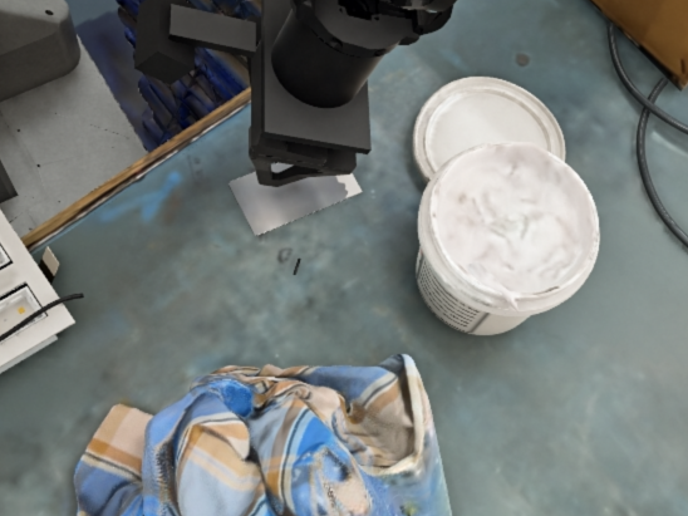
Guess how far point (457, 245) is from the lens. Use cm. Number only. 61.8
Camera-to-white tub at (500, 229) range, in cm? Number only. 62.4
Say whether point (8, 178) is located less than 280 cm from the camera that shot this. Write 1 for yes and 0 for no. 1
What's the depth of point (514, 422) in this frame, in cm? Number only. 66.6
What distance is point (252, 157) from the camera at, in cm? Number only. 54.2
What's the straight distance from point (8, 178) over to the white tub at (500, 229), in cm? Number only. 86.6
